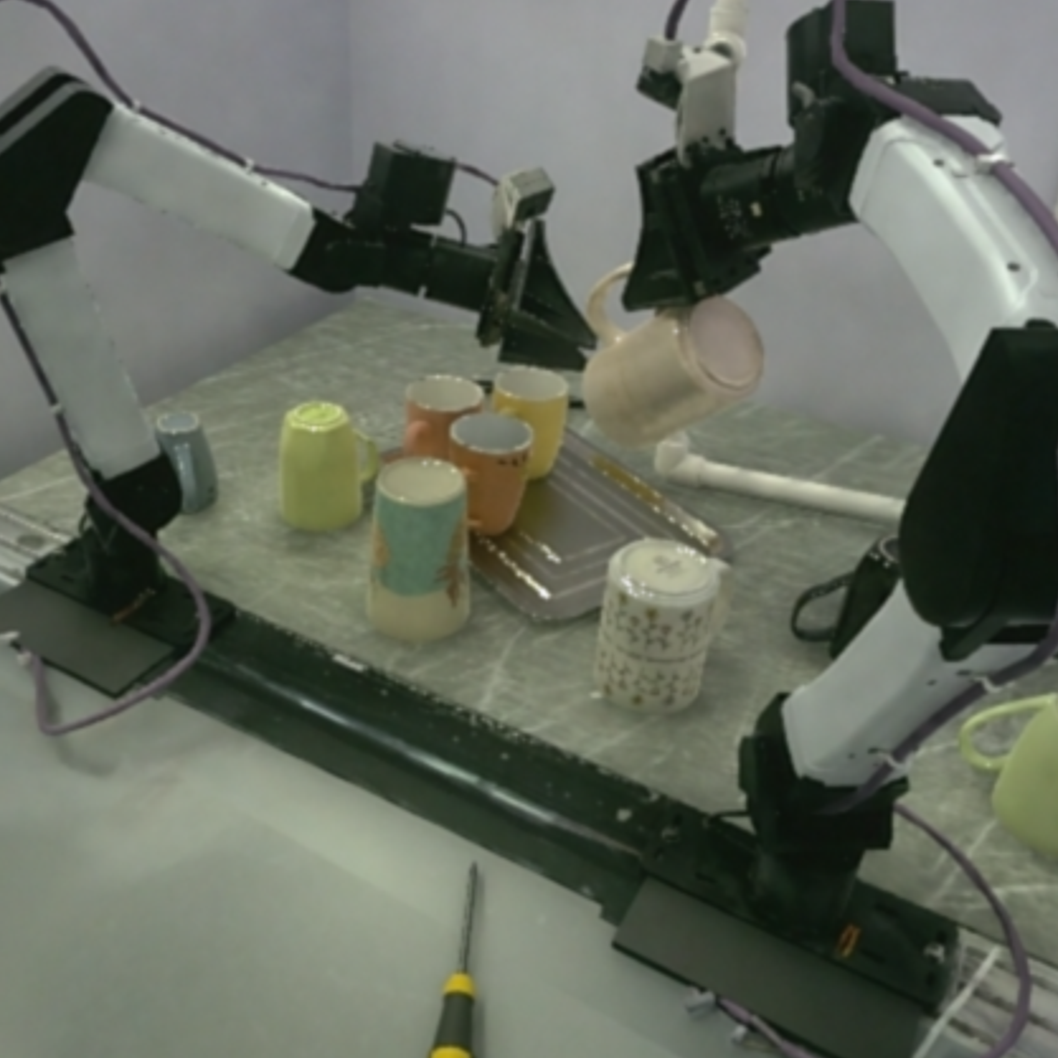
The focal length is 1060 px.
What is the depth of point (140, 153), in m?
0.754
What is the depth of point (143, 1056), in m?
0.612
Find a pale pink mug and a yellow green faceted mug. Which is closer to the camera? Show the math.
Pale pink mug: at (686, 376), depth ≈ 74.3 cm
Yellow green faceted mug: at (326, 450), depth ≈ 103.0 cm
Depths: 74.3 < 103.0
Closer: pale pink mug
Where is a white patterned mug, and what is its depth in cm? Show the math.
Position in the image: (655, 668)
Opposite edges: (648, 715), (677, 543)
Apparent span = √((677 - 648)² + (715 - 543)²) = 174 px
True span ≈ 14.2 cm
Depth = focal length · true span / apparent span = 1060 · 14.2 / 174 = 86.5 cm
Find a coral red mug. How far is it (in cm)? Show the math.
Position in the image: (501, 455)
Opposite edges: (490, 414), (490, 535)
Apparent span = 535 - 414 = 121 px
True span ≈ 12.3 cm
Depth = focal length · true span / apparent span = 1060 · 12.3 / 121 = 107.8 cm
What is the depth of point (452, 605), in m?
0.928
